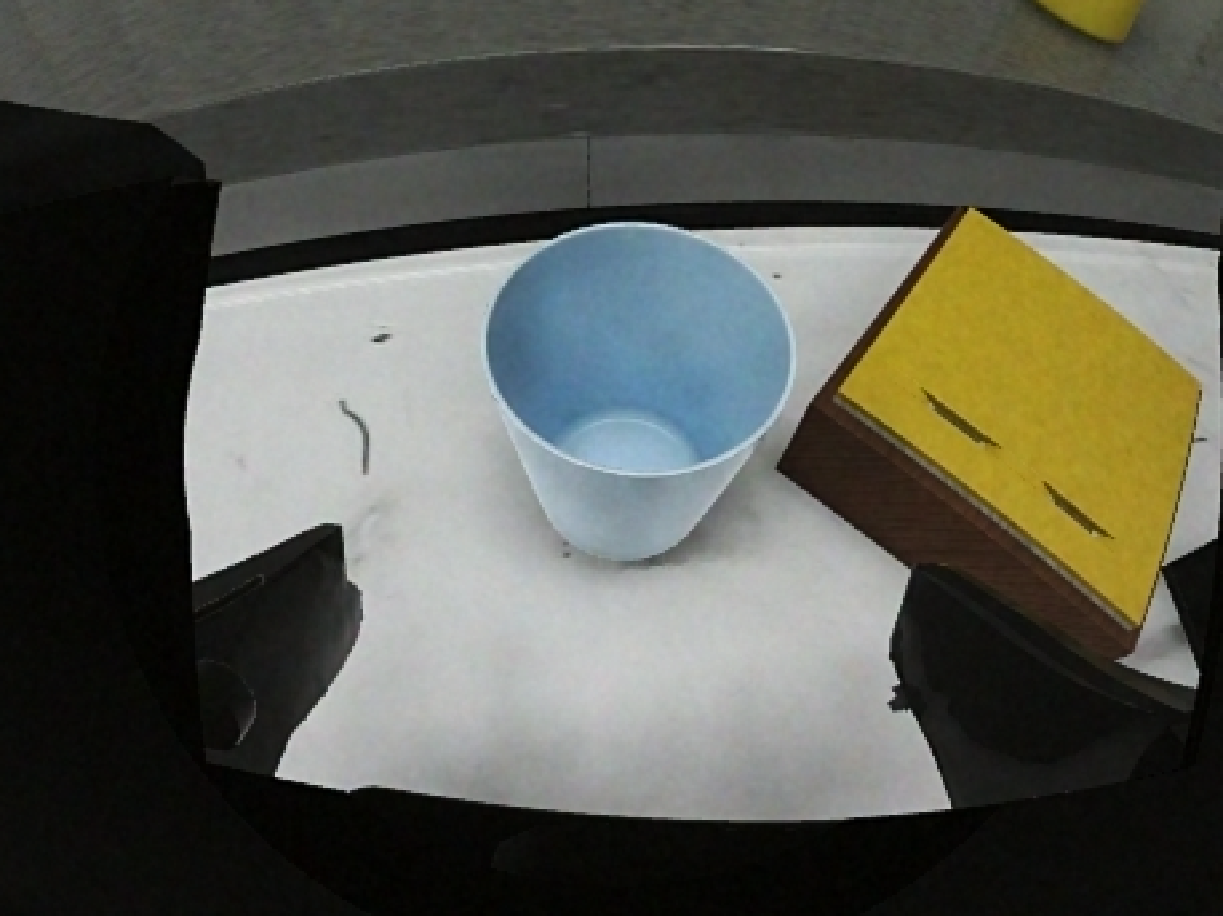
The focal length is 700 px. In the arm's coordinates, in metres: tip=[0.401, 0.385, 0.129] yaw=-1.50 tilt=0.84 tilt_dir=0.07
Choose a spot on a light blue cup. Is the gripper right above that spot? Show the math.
Light blue cup: at (628, 319)
Where the gripper would land: (612, 689)
Error right in the image: about -0.005 m (as if seen from straight overhead; perspective puts the point's pixel right of the landing spot)
Error up in the image: about 0.100 m
Image right, in the arm's axes = (cos(yaw), sin(yaw)) = (cos(-1.50), sin(-1.50)) = (0.071, -0.997)
Image up, in the arm's axes = (-sin(yaw), cos(yaw)) = (0.997, 0.071)
Move = error right * image right + error up * image up = -0.005 * (0.071, -0.997) + 0.100 * (0.997, 0.071) = (0.099, 0.012) m
New position = tip + move = (0.401, 0.385) + (0.099, 0.012) = (0.500, 0.397) m
Length of the move = sqrt(0.099^2 + 0.012^2) = 0.100 m
Lined up (within 0.02 m)? 0.100 >= 0.02, so no
